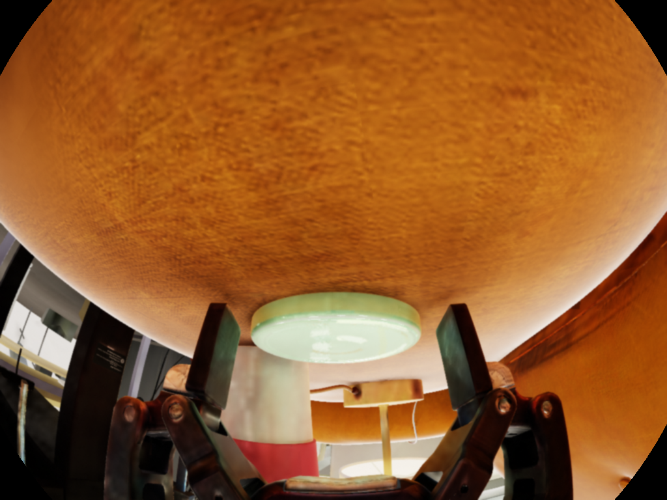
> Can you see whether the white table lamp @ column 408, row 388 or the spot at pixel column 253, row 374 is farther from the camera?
the white table lamp @ column 408, row 388
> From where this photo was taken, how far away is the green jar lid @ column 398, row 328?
10.0 cm
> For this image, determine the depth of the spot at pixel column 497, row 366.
7.2 cm
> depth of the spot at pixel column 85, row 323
25.1 cm
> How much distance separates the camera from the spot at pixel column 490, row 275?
8.8 cm
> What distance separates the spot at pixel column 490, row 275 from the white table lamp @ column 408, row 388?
27.9 cm
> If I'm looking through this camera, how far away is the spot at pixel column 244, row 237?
7.0 cm
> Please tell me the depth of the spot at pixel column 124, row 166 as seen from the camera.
4.8 cm
